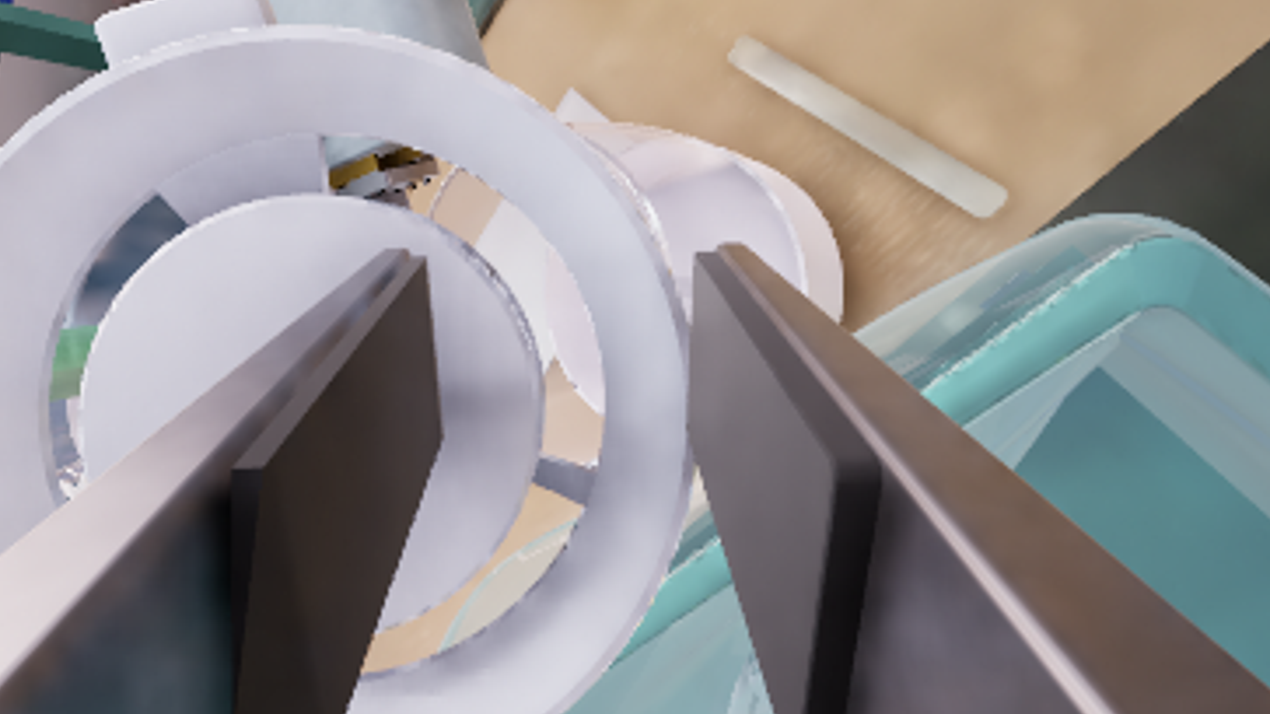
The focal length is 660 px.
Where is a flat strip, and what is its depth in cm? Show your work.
Position in the image: (827, 99)
Opposite edges: (735, 49), (996, 206)
Apparent span = sqrt((996 - 735)^2 + (206 - 49)^2) = 305 px
Real span: about 15.9 cm
Depth = focal length * real span / apparent span = 660 * 15.9 / 305 = 34.4 cm
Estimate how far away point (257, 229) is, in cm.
9.8
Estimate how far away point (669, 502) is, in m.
0.102
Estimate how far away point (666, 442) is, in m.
0.104
